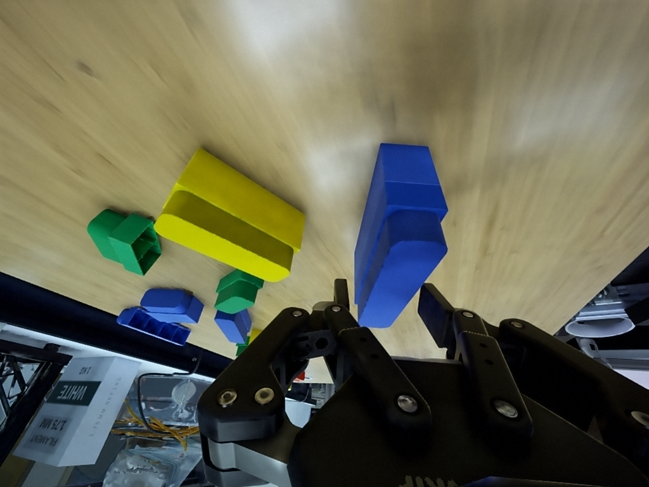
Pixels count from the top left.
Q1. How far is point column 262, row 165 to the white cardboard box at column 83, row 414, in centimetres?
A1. roughly 74.7 cm

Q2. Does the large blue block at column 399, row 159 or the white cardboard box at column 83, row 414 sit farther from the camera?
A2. the white cardboard box

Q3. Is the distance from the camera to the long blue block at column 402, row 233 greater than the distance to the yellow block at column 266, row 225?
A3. no

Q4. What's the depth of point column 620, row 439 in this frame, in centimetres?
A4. roughly 6.7 cm

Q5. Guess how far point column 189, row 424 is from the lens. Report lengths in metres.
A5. roughly 0.780 m

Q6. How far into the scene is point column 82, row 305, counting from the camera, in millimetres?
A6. roughly 554 mm

